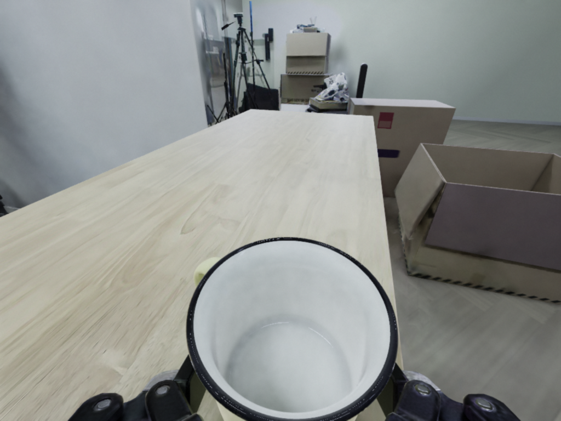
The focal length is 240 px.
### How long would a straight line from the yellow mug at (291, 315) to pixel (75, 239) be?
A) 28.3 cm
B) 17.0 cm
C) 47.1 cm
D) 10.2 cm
A)

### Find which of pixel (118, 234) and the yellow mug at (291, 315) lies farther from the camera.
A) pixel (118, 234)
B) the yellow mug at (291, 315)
A)

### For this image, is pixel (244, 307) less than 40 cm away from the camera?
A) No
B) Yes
B)

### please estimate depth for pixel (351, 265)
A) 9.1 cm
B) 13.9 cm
B)

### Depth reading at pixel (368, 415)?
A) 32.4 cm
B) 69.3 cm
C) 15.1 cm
C)

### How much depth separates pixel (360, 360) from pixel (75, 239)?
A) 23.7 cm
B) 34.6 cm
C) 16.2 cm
C)

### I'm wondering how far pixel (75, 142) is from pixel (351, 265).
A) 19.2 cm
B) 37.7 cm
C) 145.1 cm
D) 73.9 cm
C)

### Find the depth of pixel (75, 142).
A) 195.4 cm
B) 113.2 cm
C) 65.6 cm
B)

